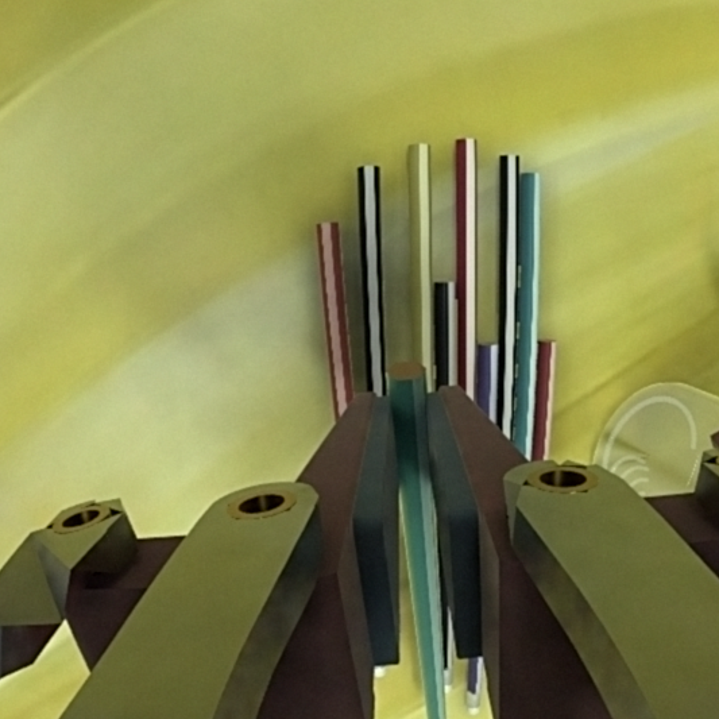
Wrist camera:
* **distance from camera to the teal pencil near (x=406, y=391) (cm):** 9.7
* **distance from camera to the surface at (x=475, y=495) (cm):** 5.3
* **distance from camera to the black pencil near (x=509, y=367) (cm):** 18.5
